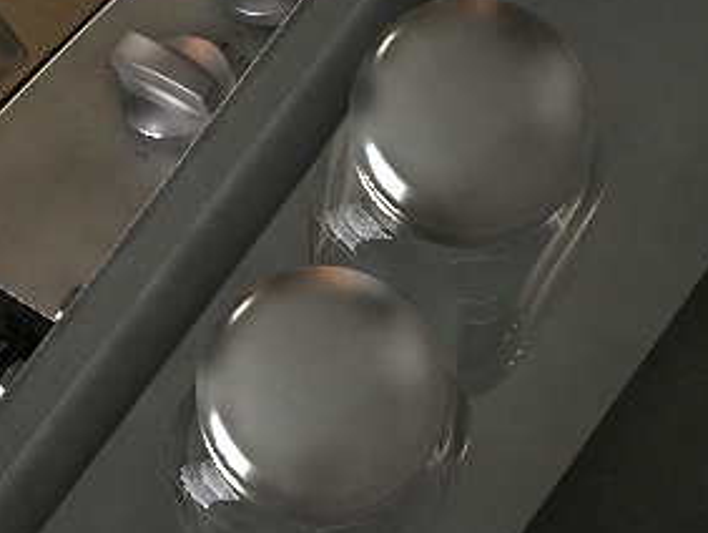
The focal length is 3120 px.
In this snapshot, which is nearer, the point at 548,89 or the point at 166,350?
the point at 548,89

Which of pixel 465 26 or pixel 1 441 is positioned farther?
pixel 1 441

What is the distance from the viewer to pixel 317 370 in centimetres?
43.6

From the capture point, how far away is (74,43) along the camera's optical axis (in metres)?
1.41

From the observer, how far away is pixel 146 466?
534 mm

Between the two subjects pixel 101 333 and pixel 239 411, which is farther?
pixel 101 333

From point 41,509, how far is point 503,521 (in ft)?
0.27

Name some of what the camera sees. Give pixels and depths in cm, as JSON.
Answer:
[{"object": "range knob", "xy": [174, 106], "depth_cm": 135.7}]

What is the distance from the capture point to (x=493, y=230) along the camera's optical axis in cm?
45.1

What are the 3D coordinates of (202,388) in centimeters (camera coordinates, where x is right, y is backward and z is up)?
(-2.1, -44.1, -1.7)

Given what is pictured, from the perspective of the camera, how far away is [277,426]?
1.427 ft

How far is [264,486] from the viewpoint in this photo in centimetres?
43.7

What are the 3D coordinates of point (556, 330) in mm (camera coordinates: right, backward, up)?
(35, -541, -11)

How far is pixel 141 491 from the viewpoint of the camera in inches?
20.98

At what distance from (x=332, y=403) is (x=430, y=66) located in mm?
52

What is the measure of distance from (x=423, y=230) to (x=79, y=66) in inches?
37.77

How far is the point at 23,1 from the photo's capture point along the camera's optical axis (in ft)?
7.73

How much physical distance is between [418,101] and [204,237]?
0.07 meters
